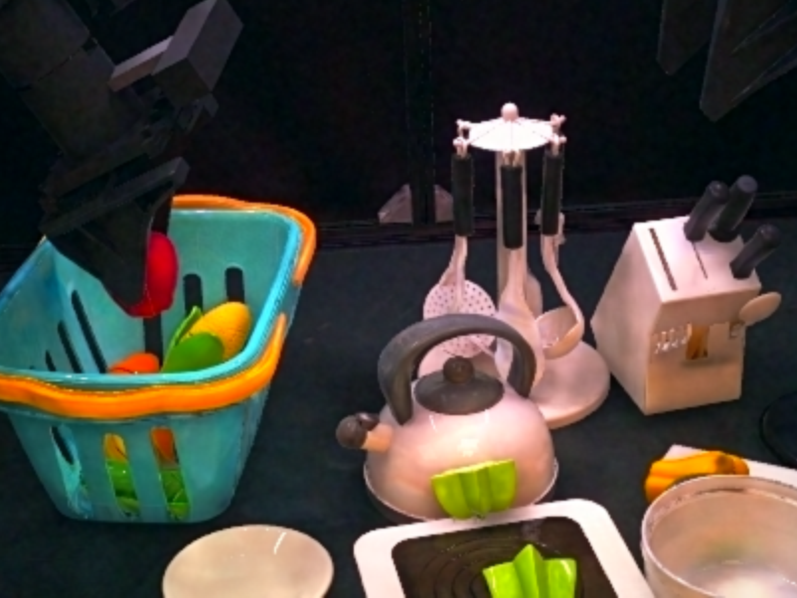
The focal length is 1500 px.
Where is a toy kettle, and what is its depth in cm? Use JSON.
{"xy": [392, 455], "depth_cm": 93.3}
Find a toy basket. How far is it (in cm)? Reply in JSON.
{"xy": [32, 320], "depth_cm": 98.3}
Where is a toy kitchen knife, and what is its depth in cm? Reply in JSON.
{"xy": [714, 189], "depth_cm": 96.2}
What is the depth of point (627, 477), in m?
0.98
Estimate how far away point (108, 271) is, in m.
0.95
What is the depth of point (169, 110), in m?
0.92
